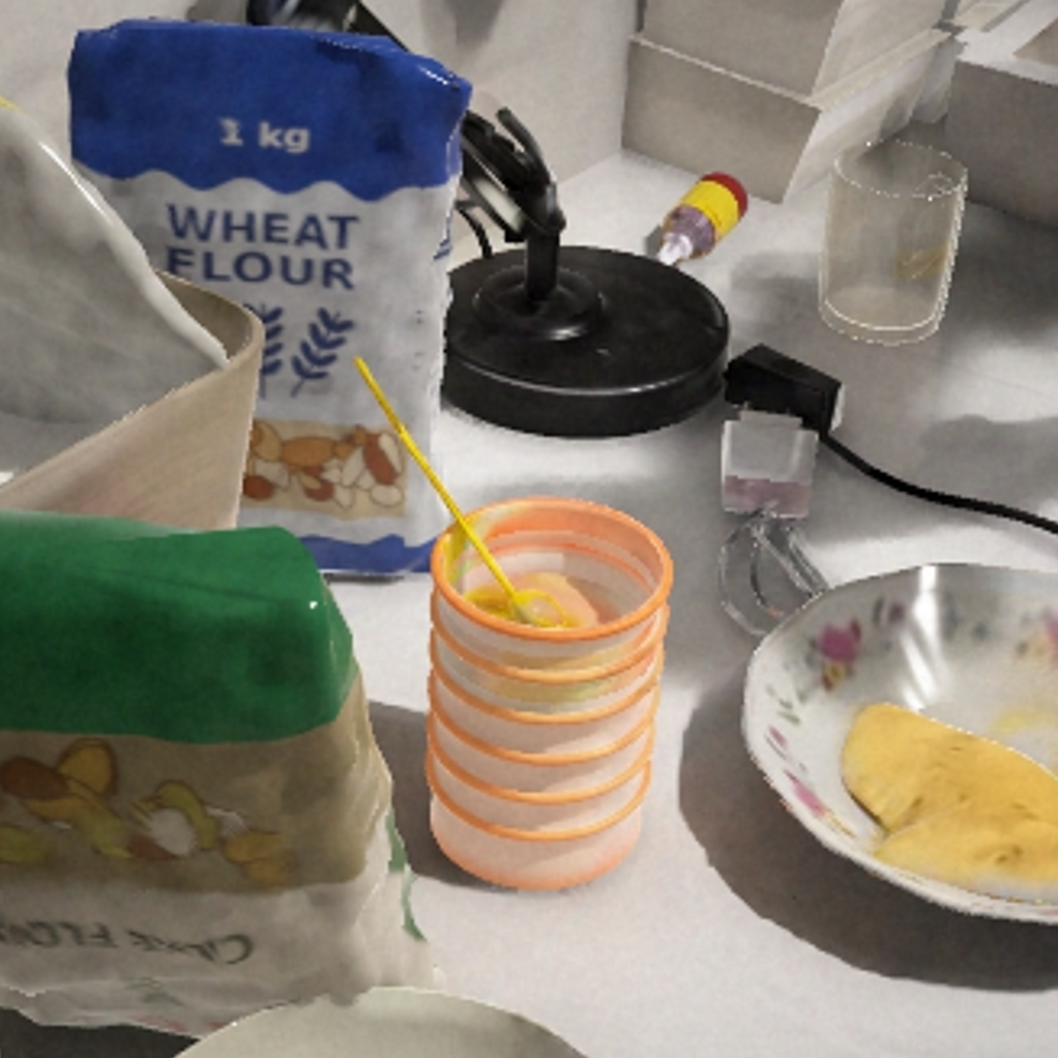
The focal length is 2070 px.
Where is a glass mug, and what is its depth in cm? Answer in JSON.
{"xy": [901, 228], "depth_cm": 105.2}
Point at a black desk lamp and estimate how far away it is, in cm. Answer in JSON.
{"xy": [584, 354], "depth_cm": 99.6}
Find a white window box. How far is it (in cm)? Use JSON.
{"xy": [1056, 105], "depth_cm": 119.2}
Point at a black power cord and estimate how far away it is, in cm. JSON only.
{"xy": [807, 399], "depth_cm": 99.5}
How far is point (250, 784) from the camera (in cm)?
52.9
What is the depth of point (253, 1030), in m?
0.598
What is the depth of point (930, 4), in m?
1.266
